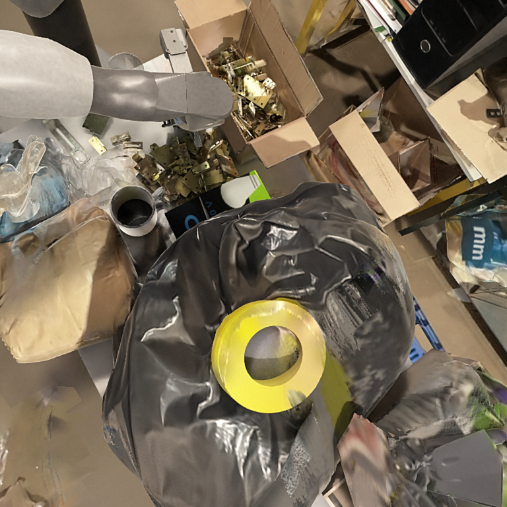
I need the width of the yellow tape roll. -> 0.150 m.
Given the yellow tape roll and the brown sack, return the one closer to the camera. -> The yellow tape roll.
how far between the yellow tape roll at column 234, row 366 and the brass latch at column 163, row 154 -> 0.503 m.
